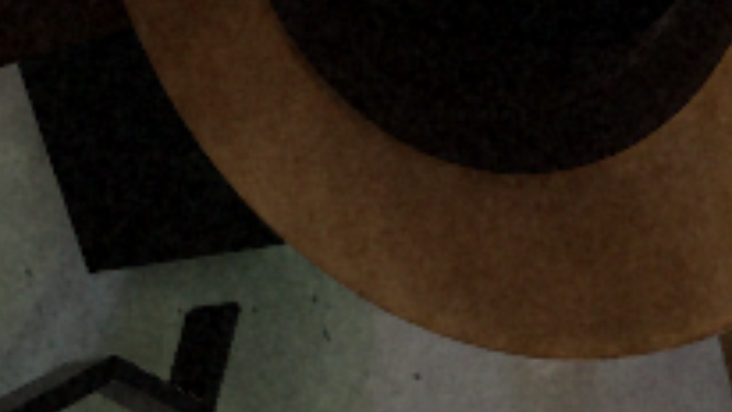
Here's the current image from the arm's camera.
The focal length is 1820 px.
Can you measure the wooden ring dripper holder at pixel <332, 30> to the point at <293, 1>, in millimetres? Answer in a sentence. The direct distance between the wooden ring dripper holder at pixel <332, 30> and the point at <293, 1> works out to 5 mm.
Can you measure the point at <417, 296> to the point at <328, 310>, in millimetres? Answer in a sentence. The direct distance between the point at <417, 296> and the point at <328, 310> works out to 133 mm.
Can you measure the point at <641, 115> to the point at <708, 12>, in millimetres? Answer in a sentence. The direct distance between the point at <641, 115> and the point at <708, 12> works out to 13 mm.
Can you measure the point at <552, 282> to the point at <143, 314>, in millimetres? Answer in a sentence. The direct distance between the point at <552, 282> and the point at <143, 314> works out to 183 mm.
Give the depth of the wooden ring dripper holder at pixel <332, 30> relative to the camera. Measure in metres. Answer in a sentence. Along the camera's viewing axis, the wooden ring dripper holder at pixel <332, 30> is 0.19 m out.
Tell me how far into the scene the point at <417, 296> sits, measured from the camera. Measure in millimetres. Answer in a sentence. The point at <417, 296> lies at roughly 194 mm from the camera.
